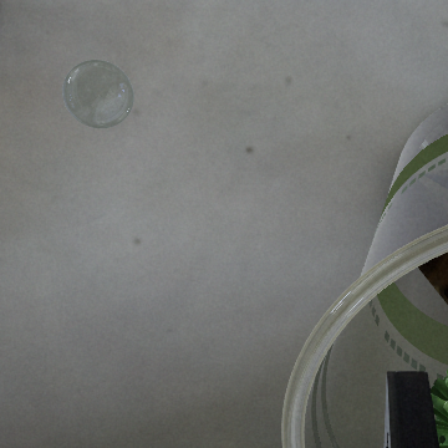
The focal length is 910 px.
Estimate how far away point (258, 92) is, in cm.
25.2
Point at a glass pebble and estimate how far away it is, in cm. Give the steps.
Location: (96, 101)
Edge pixels: (62, 93), (134, 93)
Span in the image = 134 - 62 = 72 px
Actual span ≈ 1.9 cm
Depth = focal length × actual span / span in the image = 910 × 1.9 / 72 = 24.0 cm
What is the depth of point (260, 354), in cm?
29.3
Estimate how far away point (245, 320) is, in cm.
28.7
